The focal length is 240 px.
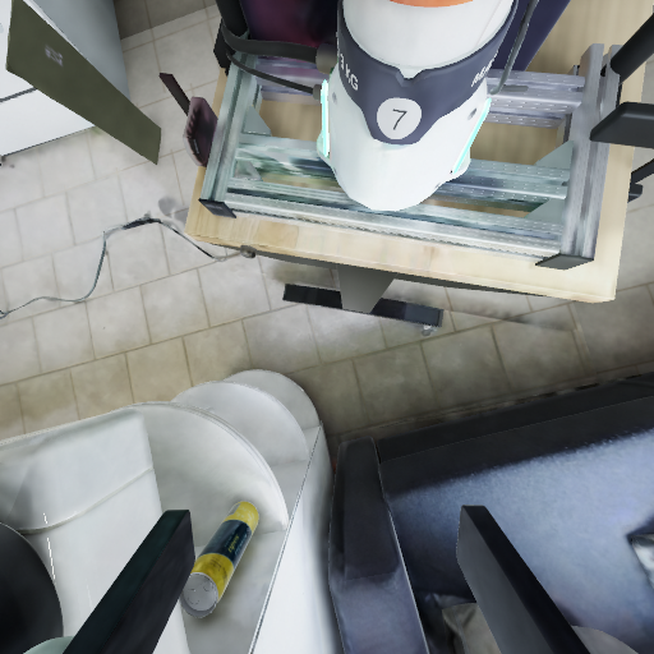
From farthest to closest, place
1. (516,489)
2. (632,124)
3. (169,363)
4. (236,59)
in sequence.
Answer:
(169,363)
(516,489)
(236,59)
(632,124)

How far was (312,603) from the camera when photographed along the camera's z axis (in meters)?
0.472

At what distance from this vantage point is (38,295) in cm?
121.1

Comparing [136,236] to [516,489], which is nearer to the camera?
[516,489]

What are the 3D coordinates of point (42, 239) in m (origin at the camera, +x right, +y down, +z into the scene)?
(-1.480, -0.456, 1.228)

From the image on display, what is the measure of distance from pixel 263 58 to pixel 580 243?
0.490 m

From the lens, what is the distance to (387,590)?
428 mm

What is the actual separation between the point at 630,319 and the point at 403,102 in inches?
55.79

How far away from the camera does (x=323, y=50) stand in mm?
272

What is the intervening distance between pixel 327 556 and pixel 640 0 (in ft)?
3.987

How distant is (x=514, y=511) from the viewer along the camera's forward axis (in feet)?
1.848

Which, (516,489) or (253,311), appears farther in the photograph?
(253,311)

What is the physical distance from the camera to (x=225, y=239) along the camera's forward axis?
0.364 m

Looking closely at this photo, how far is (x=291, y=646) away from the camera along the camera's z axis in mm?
359

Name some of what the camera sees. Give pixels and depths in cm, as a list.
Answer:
- yellow can (220, 549): 34.2 cm
- dark green rectangular panel (59, 59): 77.9 cm

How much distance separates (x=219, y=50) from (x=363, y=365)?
3.143 feet

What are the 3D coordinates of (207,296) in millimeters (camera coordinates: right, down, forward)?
(-571, -143, 1126)

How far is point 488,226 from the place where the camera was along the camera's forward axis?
30.0 centimetres
